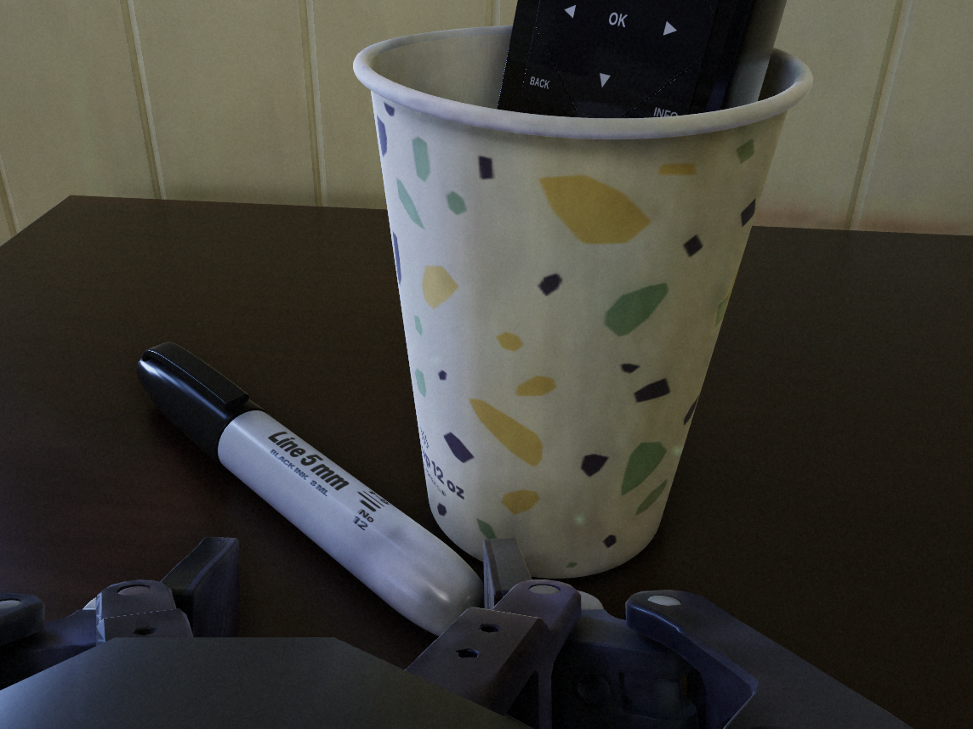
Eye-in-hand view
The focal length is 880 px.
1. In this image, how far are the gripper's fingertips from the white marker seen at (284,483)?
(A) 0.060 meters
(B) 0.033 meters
(B)
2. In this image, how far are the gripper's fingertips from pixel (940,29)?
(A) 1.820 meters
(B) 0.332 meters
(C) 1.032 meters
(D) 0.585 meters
(B)
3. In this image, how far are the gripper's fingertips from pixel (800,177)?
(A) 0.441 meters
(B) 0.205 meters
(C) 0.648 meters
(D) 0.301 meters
(D)
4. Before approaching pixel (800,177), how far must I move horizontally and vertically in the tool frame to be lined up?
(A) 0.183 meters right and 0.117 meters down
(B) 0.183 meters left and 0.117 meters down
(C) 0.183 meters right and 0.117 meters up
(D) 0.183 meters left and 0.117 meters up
(C)
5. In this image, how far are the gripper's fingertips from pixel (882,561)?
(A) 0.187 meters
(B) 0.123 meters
(B)
